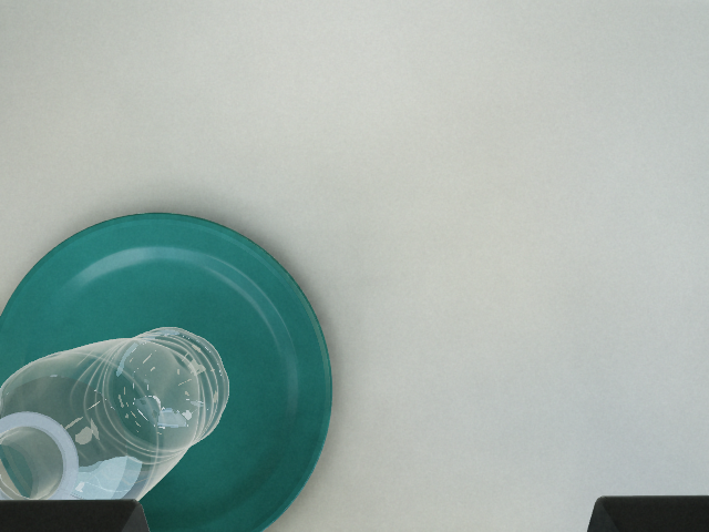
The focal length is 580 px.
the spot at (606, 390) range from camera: 28.6 cm.
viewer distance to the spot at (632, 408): 28.5 cm.
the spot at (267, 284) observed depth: 28.1 cm.
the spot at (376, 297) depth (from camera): 29.1 cm.
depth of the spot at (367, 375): 29.1 cm.
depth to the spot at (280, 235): 29.4 cm.
